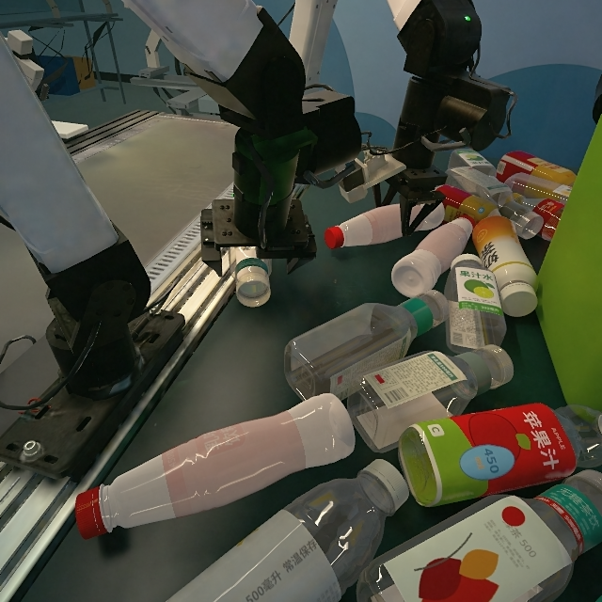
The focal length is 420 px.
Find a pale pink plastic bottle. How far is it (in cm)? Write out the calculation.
Position in the image: (176, 471)
Edges: (100, 514), (349, 416)
Size in the image = √((349 − 100)² + (514 − 416)²) = 268 px
Actual size ≈ 19.0 cm
Distance from the camera = focal length × actual size / size in the image = 420 × 19.0 / 268 = 29.8 cm
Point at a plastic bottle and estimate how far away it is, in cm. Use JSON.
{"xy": [478, 463], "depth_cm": 30.0}
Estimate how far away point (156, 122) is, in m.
1.134
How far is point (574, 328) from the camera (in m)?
0.418
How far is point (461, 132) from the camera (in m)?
0.484
